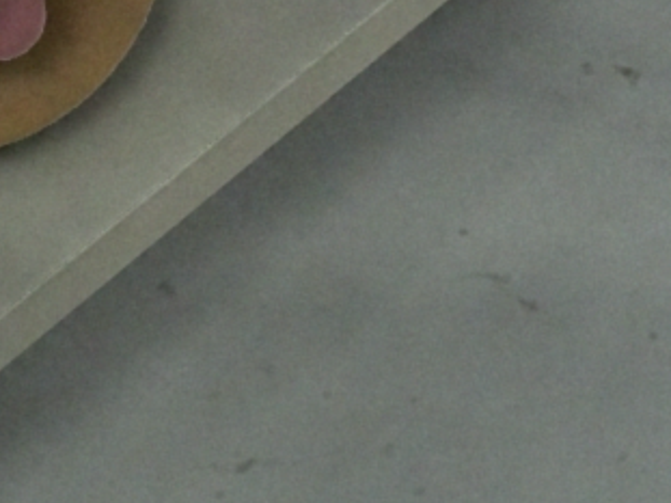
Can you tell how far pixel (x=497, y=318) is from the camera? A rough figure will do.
25 cm

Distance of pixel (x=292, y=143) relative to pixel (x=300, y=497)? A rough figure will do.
7 cm

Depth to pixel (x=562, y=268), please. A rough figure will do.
26 cm

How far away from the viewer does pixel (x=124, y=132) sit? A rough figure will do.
19 cm

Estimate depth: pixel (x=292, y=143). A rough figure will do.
26 cm

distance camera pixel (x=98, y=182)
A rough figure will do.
19 cm

